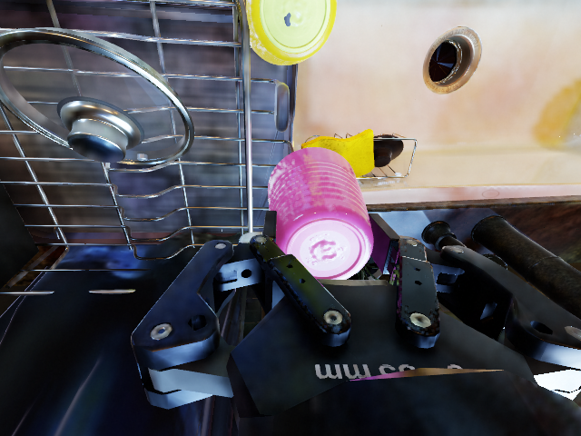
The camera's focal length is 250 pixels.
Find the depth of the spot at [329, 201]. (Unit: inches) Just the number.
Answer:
5.4
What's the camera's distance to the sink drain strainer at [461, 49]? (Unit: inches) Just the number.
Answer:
21.4
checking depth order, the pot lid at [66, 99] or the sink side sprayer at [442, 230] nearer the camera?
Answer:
pot lid
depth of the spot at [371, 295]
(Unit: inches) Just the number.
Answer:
3.7
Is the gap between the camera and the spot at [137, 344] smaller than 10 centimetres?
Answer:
Yes.
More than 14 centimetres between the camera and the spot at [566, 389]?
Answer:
No.
